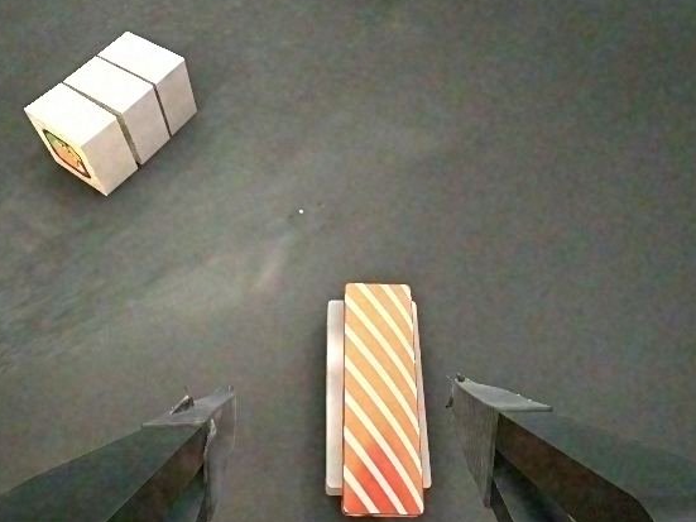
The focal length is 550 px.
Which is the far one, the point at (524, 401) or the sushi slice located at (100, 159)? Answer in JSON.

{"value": "sushi slice located at (100, 159)"}

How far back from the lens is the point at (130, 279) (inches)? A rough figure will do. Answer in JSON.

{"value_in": 9}

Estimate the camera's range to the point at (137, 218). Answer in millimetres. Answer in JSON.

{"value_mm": 256}

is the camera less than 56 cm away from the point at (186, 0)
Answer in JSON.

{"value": true}

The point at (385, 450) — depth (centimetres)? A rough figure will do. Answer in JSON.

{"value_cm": 18}

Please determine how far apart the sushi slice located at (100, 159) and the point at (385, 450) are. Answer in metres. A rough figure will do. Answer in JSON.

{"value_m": 0.18}

